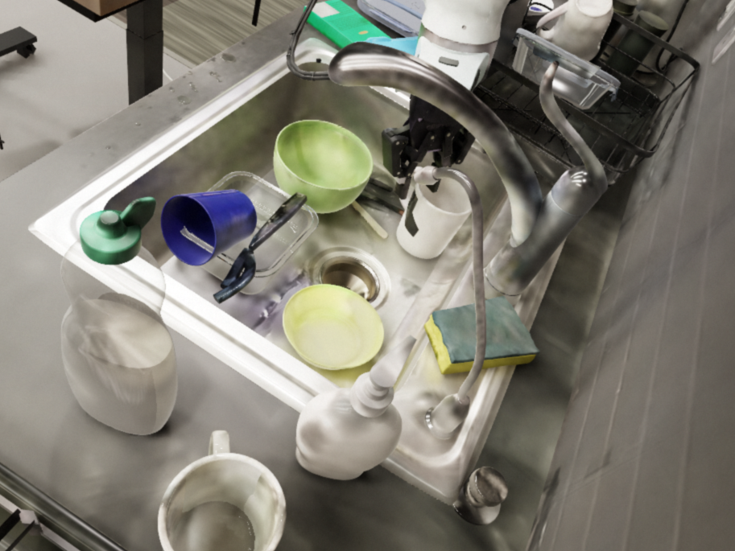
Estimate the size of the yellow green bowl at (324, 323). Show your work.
True size: about 12.5 cm
Edge pixels: (283, 326), (382, 326)
Size in pixels = 382 - 283 = 99 px
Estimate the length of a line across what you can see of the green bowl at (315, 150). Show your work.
True size: about 14.5 cm
Edge pixels: (277, 135), (362, 191)
Size in pixels = sqrt((362 - 277)^2 + (191 - 135)^2) = 102 px
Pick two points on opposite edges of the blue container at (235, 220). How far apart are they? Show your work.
True size: about 11.1 cm
Edge pixels: (162, 232), (256, 223)
Size in pixels = sqrt((256 - 162)^2 + (232 - 223)^2) = 94 px
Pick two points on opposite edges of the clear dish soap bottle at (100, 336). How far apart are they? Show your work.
True size: about 7.1 cm
Edge pixels: (61, 337), (170, 336)
Size in pixels = sqrt((170 - 61)^2 + (337 - 336)^2) = 109 px
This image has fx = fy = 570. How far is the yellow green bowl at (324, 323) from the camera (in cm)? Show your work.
Depth = focal length * true size / size in pixels = 570 * 12.5 / 99 = 72.0 cm
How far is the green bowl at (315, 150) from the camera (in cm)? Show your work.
Depth = focal length * true size / size in pixels = 570 * 14.5 / 102 = 81.0 cm
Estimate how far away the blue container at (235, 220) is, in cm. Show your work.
Depth = focal length * true size / size in pixels = 570 * 11.1 / 94 = 67.3 cm
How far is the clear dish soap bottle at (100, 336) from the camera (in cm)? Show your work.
Depth = focal length * true size / size in pixels = 570 * 7.1 / 109 = 37.1 cm
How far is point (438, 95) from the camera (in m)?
0.530
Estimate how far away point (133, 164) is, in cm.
63.1
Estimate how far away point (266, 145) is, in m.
0.886
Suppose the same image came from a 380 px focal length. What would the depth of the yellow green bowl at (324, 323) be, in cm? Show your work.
Depth = focal length * true size / size in pixels = 380 * 12.5 / 99 = 48.0 cm
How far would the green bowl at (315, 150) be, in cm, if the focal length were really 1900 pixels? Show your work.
Depth = focal length * true size / size in pixels = 1900 * 14.5 / 102 = 270.1 cm
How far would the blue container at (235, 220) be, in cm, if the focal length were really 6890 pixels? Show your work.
Depth = focal length * true size / size in pixels = 6890 * 11.1 / 94 = 813.6 cm
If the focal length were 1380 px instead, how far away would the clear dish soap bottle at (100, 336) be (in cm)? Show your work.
Depth = focal length * true size / size in pixels = 1380 * 7.1 / 109 = 89.9 cm
